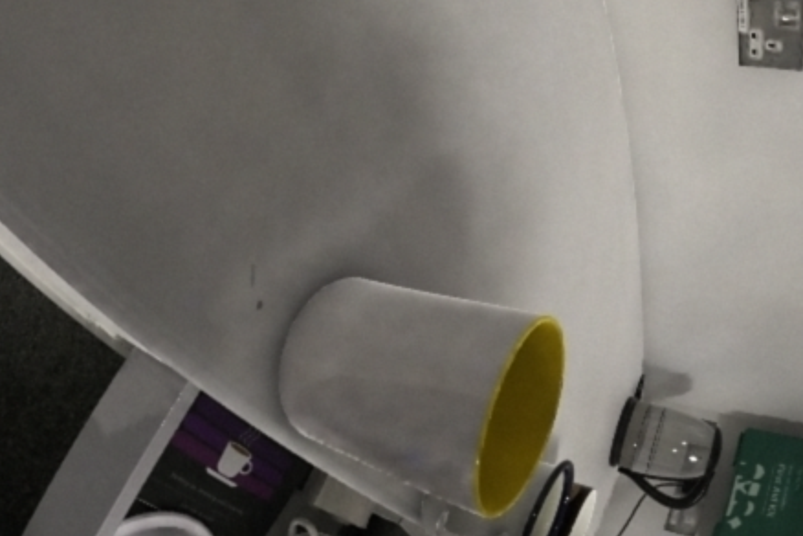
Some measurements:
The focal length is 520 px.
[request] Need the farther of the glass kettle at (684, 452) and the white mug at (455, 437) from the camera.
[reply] The glass kettle.
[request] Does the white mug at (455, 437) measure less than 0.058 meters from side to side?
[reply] No.
